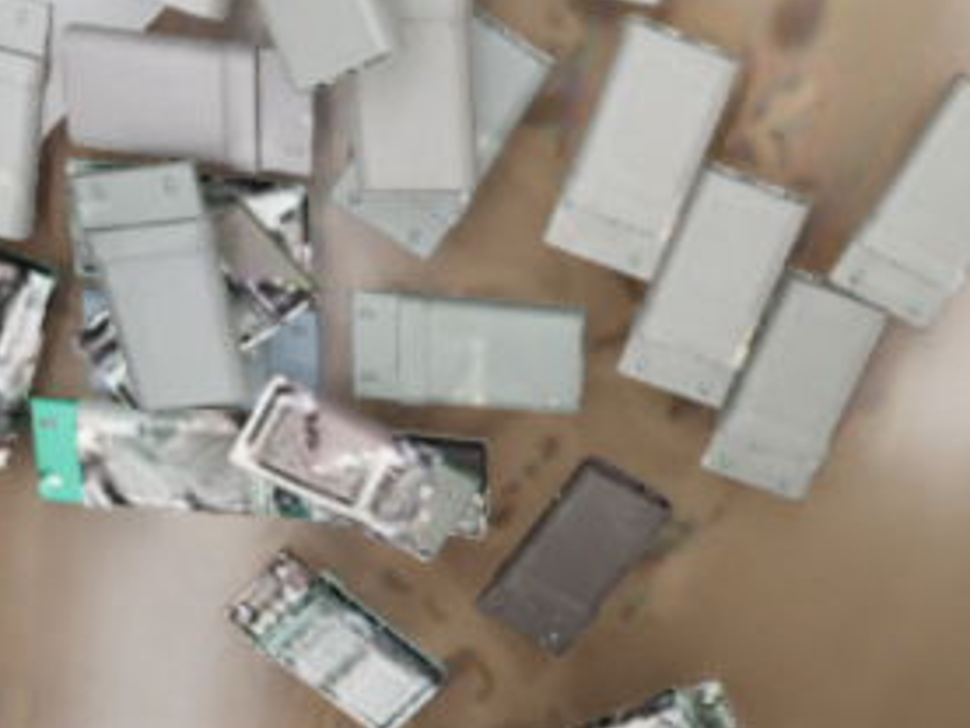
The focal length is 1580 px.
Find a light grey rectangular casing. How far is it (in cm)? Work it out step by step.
Pixel: (719, 257)
Endpoints: (667, 391), (755, 178)
Size in pixels = sqrt((755 - 667)^2 + (391 - 178)^2) = 230 px
Real size: about 1.7 cm
Distance from the camera = focal length * real size / size in pixels = 1580 * 1.7 / 230 = 11.7 cm
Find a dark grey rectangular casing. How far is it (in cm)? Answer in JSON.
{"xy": [576, 544], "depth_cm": 12.0}
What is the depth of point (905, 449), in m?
0.120
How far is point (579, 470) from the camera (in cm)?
11.7
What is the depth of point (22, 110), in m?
0.106
